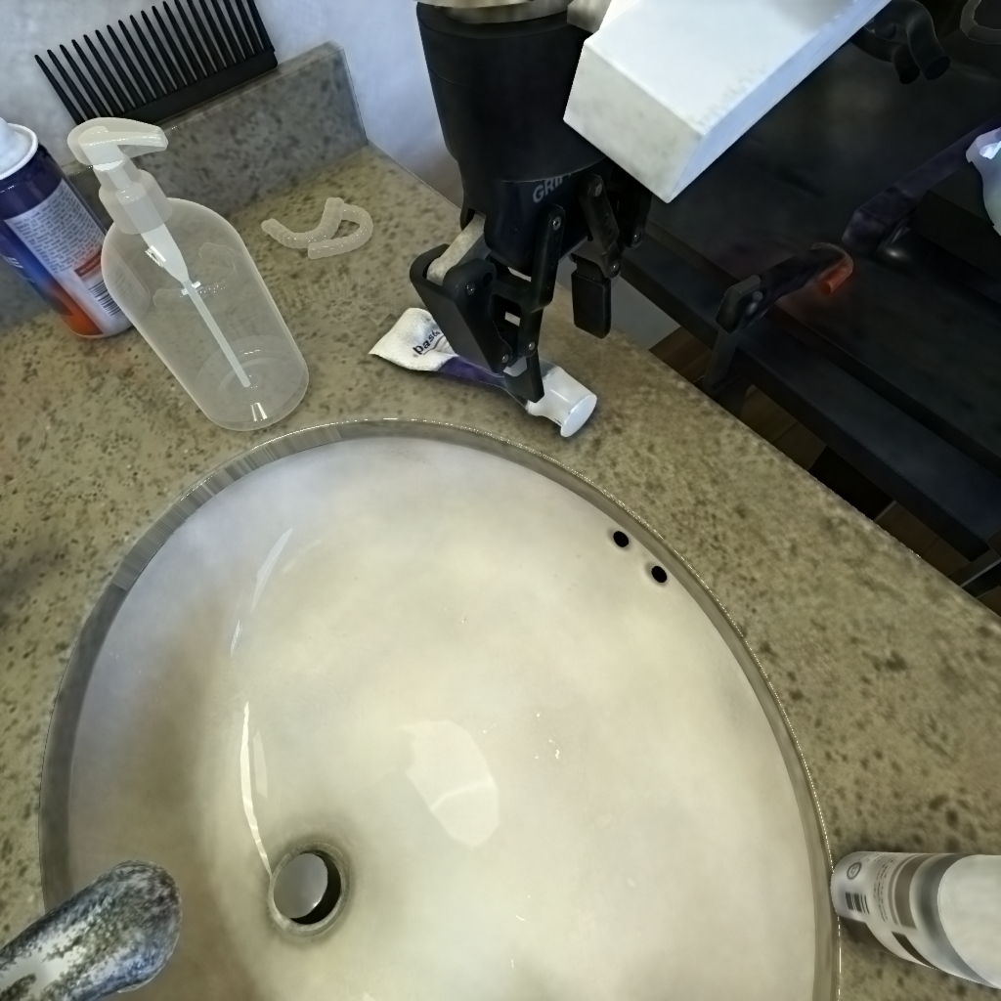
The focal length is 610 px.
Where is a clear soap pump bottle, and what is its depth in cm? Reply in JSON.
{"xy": [236, 369], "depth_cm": 35.1}
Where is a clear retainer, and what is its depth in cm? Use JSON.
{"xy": [277, 230], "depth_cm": 48.7}
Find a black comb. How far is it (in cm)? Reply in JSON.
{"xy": [264, 65], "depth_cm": 46.4}
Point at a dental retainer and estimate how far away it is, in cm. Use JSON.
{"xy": [341, 246], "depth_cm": 47.6}
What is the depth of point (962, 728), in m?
0.29
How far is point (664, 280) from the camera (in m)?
0.45
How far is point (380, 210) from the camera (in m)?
0.50
